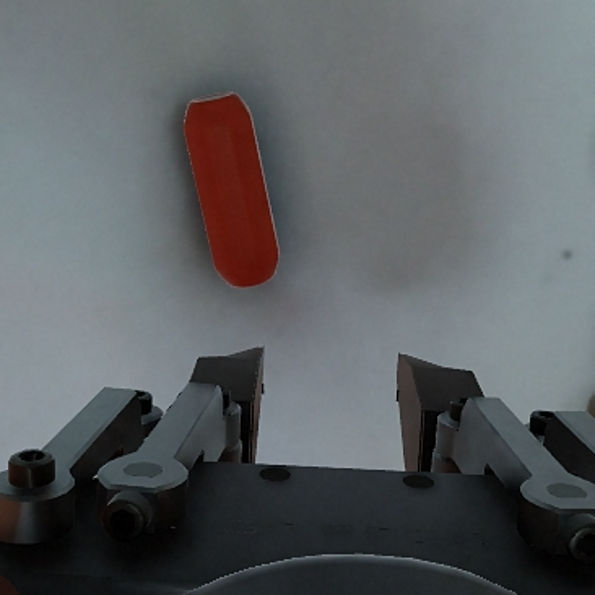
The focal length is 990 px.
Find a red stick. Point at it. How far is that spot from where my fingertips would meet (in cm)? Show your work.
Where the fingertips would meet: at (327, 363), depth ≈ 23.3 cm
Red stick: at (238, 264), depth ≈ 25.7 cm
Ahead = object depth - fingertip depth = 25.7 - 23.3 = 2.4 cm
Right of the fingertips ≈ -2.2 cm
Down from the fingertips ≈ -2.2 cm
Straight-line distance = √(ahead² + right² + down²) = √(2.4² + (-2.2)² + (-2.2)²) = 3.9 cm
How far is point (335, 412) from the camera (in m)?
0.288
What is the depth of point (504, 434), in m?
0.139
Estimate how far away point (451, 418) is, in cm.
16.5
